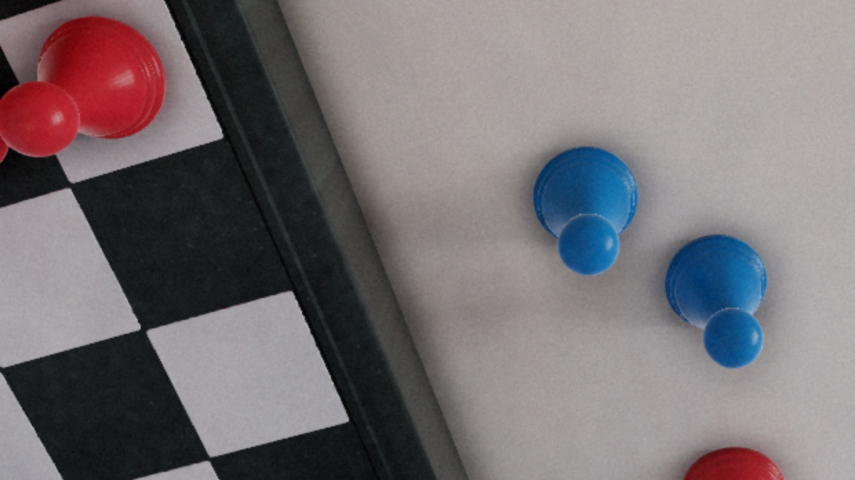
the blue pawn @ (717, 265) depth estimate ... 5.8 inches
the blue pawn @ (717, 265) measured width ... 0.5 inches
